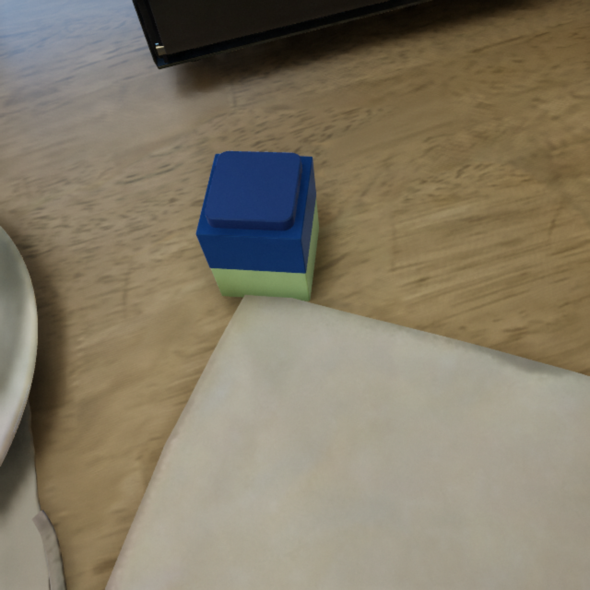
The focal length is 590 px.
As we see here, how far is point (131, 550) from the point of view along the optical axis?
0.549 feet

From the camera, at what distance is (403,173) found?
230 millimetres

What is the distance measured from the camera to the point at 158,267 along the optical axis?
0.720 feet

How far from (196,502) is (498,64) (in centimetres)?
21.3

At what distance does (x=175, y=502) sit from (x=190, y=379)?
40 mm

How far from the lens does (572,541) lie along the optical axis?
0.524 feet

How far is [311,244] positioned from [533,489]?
10.0 centimetres

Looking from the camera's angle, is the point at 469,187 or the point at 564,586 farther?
the point at 469,187

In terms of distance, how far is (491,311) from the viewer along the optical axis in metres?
0.198

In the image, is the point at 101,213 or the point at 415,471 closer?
the point at 415,471

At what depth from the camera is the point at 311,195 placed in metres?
0.190

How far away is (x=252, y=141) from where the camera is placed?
0.807ft

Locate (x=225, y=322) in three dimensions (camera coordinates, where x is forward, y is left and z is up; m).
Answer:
(0.206, 0.024, -0.009)

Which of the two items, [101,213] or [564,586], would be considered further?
[101,213]

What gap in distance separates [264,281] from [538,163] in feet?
0.383

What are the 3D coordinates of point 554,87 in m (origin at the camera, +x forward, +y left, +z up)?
(0.245, -0.107, 0.086)

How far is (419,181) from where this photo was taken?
0.228 metres

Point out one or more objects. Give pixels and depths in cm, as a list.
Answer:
- blue block (251, 230): 17.6 cm
